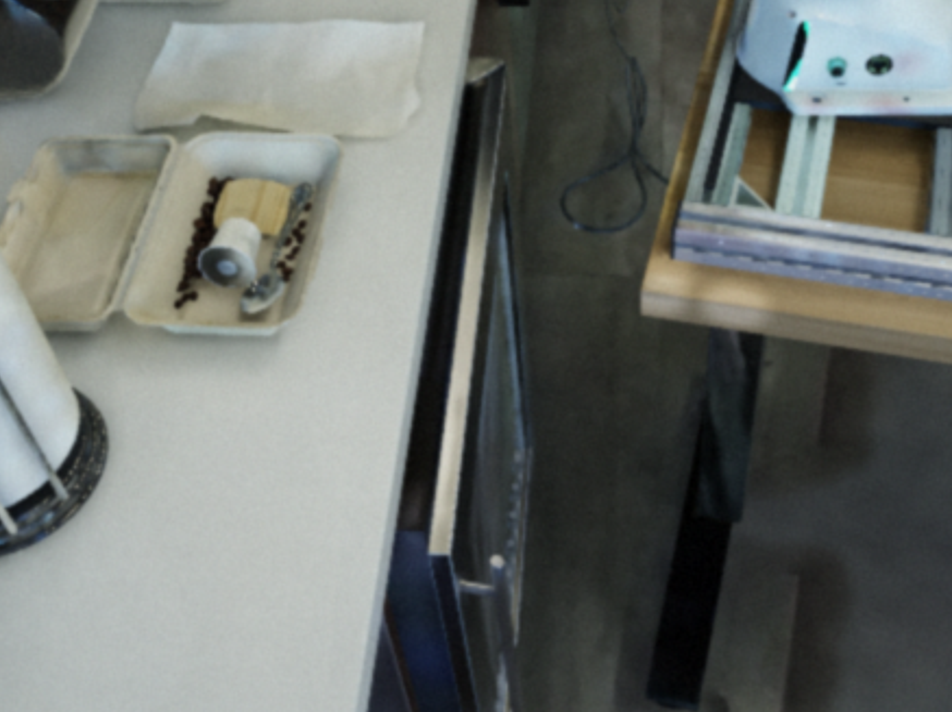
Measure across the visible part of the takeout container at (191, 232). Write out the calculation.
Real size ≈ 29.5 cm
Opposite edges: (0, 228), (322, 235)
Apparent size = sqrt((322 - 0)^2 + (235 - 228)^2) = 322 px
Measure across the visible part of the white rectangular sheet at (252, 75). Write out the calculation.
Real size ≈ 27.8 cm
Opposite edges: (150, 72), (413, 80)
Apparent size = sqrt((413 - 150)^2 + (80 - 72)^2) = 263 px
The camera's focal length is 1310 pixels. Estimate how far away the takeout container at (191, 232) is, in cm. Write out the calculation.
Depth = focal length * real size / apparent size = 1310 * 29.5 / 322 = 120.0 cm
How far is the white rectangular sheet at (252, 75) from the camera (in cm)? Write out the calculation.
Depth = focal length * real size / apparent size = 1310 * 27.8 / 263 = 138.5 cm
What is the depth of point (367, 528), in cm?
97.8
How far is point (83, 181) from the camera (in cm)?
124.3
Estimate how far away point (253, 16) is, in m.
1.418
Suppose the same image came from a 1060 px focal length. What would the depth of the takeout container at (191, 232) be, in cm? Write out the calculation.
Depth = focal length * real size / apparent size = 1060 * 29.5 / 322 = 97.1 cm
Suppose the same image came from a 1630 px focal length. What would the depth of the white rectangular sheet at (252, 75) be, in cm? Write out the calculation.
Depth = focal length * real size / apparent size = 1630 * 27.8 / 263 = 172.3 cm
